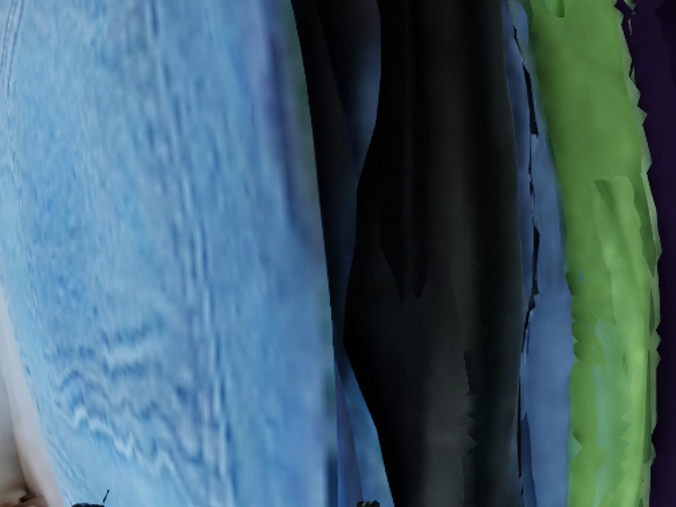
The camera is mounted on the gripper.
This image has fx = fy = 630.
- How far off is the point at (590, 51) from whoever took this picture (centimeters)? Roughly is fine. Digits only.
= 13
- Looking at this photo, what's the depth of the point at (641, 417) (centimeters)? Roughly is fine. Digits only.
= 13
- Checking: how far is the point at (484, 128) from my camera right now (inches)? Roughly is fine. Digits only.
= 4
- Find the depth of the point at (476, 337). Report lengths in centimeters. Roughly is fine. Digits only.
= 11
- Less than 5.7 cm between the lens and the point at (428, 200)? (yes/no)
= No.
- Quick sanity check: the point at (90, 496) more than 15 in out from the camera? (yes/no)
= No.
